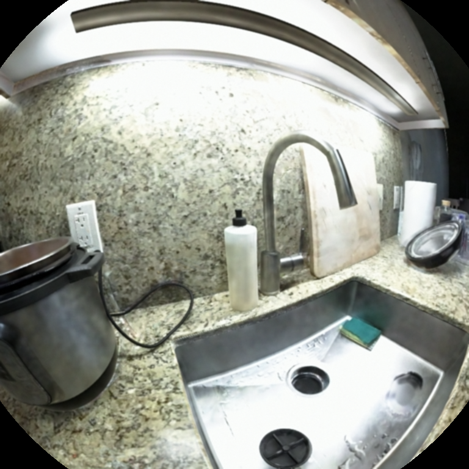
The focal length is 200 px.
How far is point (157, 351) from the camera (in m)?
0.285
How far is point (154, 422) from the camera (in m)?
0.153
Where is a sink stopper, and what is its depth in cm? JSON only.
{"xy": [290, 441], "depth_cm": 19.8}
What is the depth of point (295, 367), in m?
0.392
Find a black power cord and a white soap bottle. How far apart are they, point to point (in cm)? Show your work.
Black power cord: pixel (99, 284), depth: about 25.9 cm
White soap bottle: pixel (239, 240), depth: about 35.8 cm
Offset in the image plane: about 23.5 cm
Depth offset = 35.8 - 25.9 = 9.9 cm
Total distance = sqrt(offset in the image plane^2 + depth offset^2) = sqrt(23.5^2 + 9.9^2) = 25.5 cm
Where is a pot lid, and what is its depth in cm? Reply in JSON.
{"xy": [422, 254], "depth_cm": 44.8}
